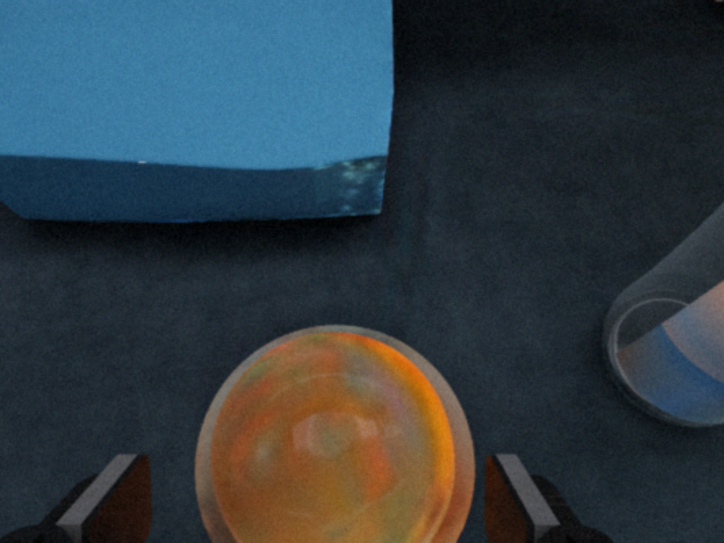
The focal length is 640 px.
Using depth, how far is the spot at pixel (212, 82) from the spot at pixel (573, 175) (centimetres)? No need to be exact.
About 14 centimetres.
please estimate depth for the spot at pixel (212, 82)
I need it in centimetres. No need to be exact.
Somewhere near 20 centimetres.
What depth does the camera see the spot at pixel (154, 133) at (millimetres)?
Looks like 192 millimetres.
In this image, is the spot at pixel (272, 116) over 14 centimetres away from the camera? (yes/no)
Yes
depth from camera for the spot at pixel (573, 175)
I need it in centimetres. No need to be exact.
Its depth is about 25 centimetres.
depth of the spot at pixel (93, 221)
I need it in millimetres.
That's 238 millimetres.
